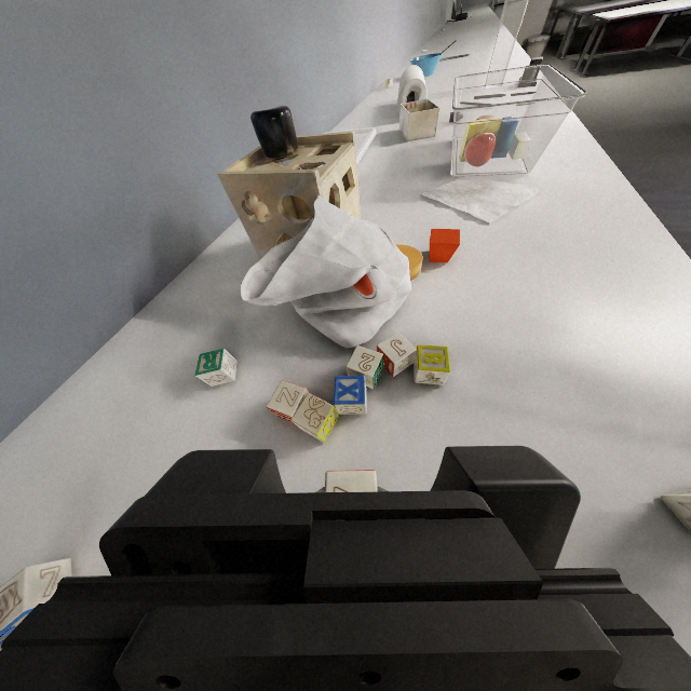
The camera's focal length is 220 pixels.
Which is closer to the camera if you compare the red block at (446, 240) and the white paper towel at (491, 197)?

The red block

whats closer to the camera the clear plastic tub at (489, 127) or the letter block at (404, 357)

The letter block

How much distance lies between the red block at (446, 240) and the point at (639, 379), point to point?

25.5 centimeters

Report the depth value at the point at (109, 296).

33.3 centimeters

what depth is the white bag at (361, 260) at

25.4 centimeters

